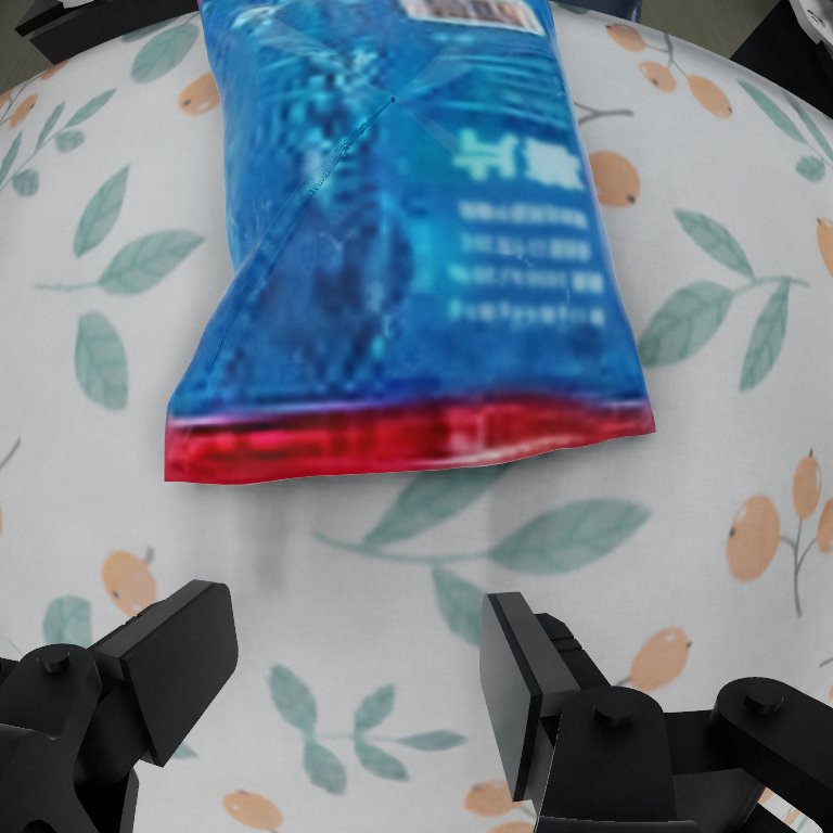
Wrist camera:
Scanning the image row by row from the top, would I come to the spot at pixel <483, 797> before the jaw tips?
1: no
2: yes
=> 1
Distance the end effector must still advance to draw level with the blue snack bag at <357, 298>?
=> 7 mm
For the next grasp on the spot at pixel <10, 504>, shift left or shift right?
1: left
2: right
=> 1
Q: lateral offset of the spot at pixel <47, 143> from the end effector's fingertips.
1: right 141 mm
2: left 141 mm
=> 2
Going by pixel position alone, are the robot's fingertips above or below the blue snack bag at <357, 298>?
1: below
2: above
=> 1
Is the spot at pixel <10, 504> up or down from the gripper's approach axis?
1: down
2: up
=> 2
